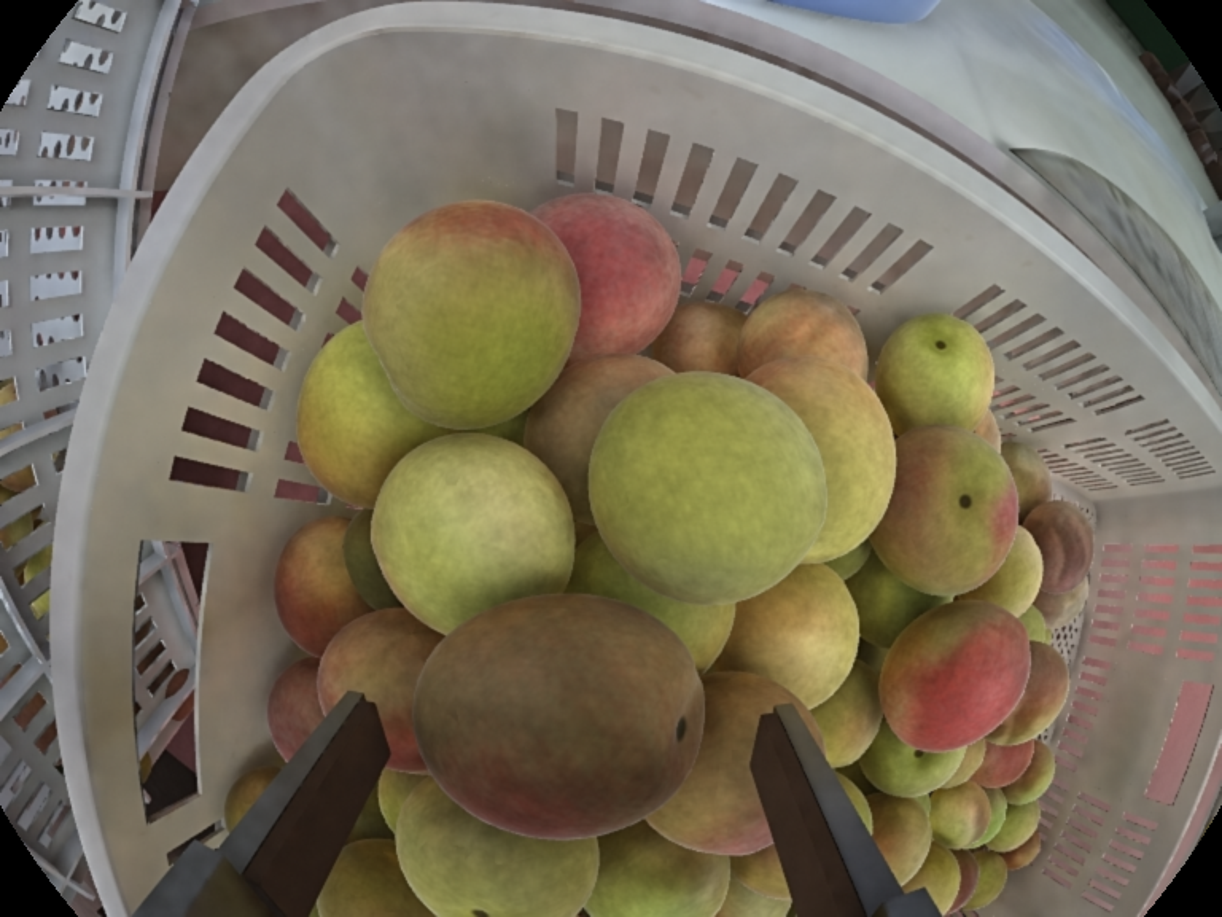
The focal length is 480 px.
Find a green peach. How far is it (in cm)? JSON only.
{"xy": [748, 494], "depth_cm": 8.6}
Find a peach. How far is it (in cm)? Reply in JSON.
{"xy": [484, 273], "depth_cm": 8.9}
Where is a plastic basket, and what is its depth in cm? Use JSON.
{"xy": [473, 113], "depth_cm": 11.8}
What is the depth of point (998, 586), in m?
0.179
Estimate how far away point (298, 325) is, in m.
0.130
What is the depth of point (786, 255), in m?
0.152
